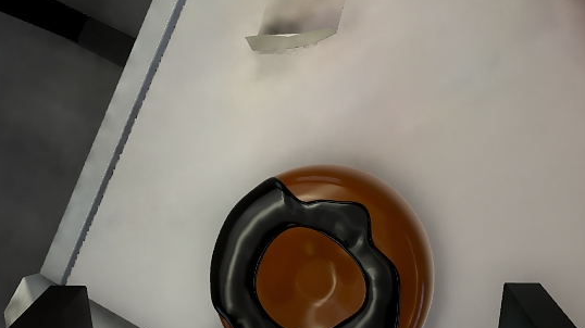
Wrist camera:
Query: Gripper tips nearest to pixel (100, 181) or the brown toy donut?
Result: The brown toy donut
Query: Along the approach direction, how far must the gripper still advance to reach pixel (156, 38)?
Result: 0.058 meters
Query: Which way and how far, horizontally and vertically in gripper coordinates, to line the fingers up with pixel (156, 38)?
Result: Left by 0.047 meters, up by 0.056 meters
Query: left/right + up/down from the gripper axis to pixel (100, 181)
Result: Left by 0.066 meters, up by 0.011 meters
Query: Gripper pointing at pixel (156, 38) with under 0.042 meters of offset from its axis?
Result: No
